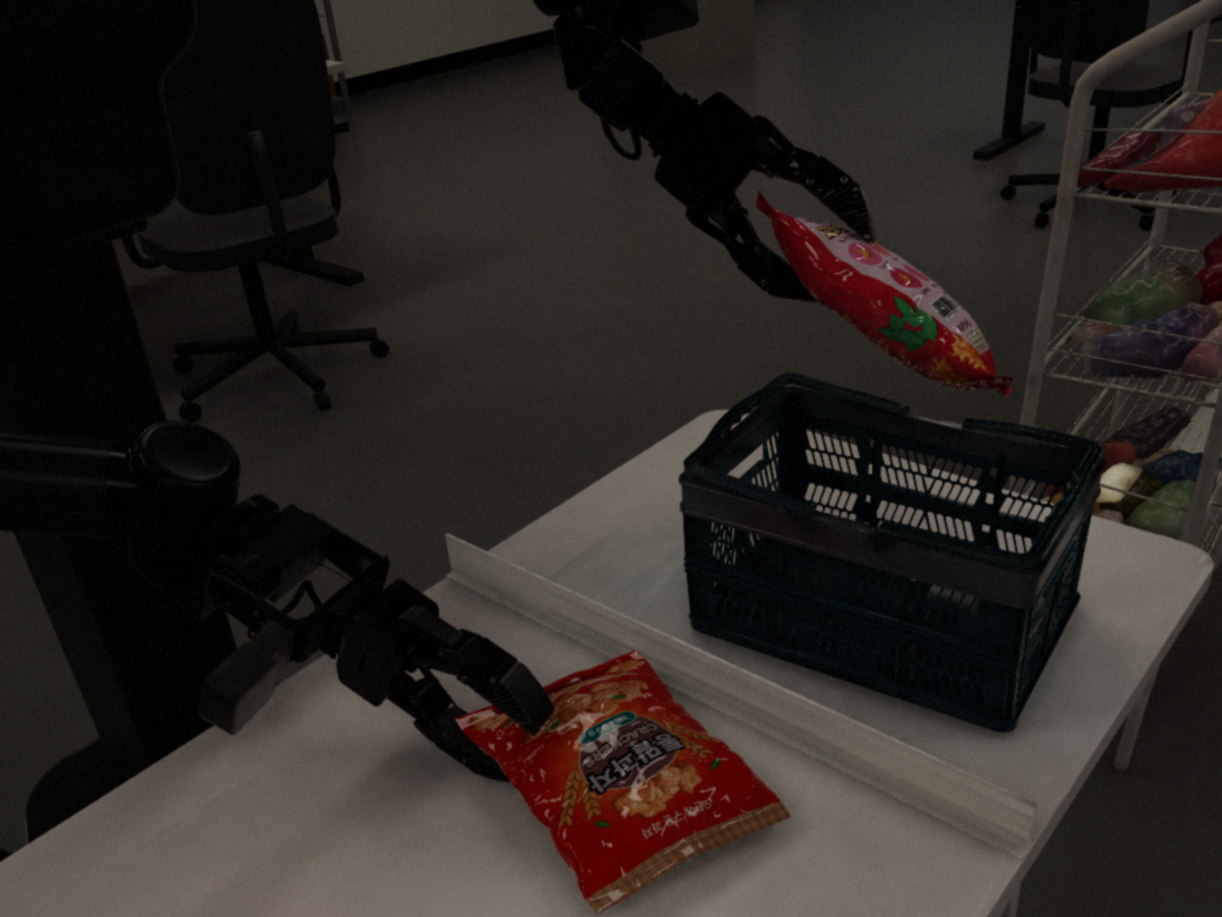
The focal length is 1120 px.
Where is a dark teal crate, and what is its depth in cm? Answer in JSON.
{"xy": [998, 630], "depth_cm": 84.5}
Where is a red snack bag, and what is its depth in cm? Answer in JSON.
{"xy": [920, 331], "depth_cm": 78.4}
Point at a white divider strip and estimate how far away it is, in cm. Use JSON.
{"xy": [504, 585], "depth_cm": 106.4}
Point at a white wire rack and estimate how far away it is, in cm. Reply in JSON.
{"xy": [1107, 63], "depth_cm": 137.1}
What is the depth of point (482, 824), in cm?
83.4
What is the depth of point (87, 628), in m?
1.305
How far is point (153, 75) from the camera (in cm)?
95.6
